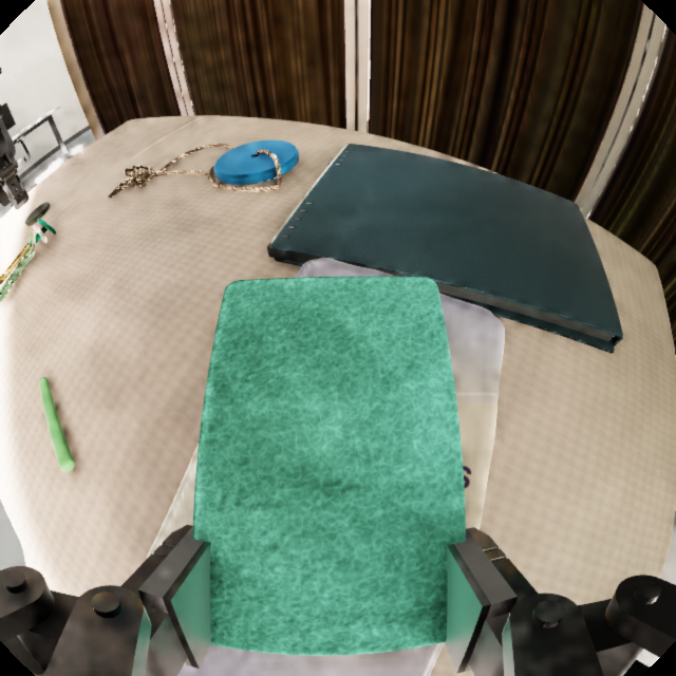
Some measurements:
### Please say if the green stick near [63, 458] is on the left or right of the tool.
Left.

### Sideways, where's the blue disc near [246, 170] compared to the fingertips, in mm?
Left 99mm.

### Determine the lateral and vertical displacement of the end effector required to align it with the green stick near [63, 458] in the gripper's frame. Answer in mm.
Left 182mm, then down 24mm.

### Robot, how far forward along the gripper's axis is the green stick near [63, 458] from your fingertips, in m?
Approx. 0.078m.

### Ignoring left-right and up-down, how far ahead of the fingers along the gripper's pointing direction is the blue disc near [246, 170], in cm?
Approx. 22.6cm.

